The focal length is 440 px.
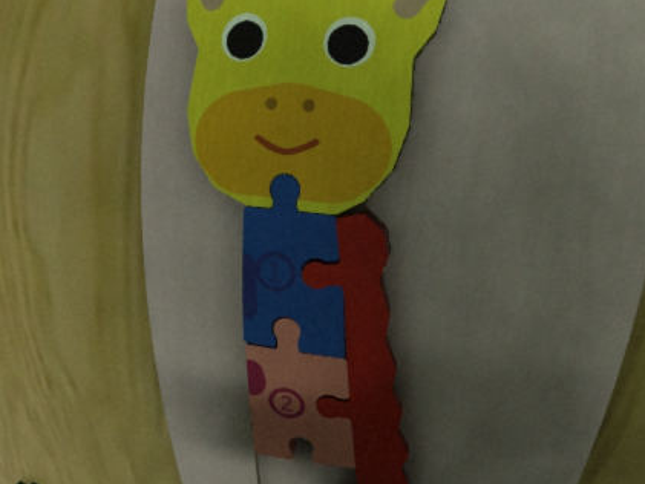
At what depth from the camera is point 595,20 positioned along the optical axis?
80 mm

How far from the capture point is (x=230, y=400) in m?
0.125

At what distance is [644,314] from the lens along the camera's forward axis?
100 mm

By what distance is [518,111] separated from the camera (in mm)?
90

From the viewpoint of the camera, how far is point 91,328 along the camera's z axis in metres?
0.138

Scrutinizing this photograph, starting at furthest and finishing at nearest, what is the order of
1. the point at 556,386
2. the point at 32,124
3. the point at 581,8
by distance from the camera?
the point at 32,124
the point at 556,386
the point at 581,8

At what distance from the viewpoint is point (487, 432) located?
0.112m

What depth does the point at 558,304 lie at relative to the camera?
0.099 meters

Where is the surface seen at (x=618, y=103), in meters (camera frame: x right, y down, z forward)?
(0.069, -0.033, 0.084)

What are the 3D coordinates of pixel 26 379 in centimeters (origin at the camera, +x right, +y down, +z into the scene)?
(-12.9, 5.8, 15.5)

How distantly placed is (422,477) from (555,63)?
0.122 meters

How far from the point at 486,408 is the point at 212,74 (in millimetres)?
112

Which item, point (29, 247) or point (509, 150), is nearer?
point (509, 150)

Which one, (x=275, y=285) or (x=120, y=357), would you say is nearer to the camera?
(x=275, y=285)

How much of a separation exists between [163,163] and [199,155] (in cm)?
1.4

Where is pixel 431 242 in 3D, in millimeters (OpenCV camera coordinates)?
(26, 0, 101)

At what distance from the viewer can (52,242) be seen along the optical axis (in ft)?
0.436

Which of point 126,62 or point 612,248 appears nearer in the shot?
point 612,248

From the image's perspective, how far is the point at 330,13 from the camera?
0.090 m

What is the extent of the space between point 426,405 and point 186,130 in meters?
0.096

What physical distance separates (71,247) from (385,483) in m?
0.123

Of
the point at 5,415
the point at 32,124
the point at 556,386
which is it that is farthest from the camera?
the point at 5,415

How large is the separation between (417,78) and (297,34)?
2.9cm
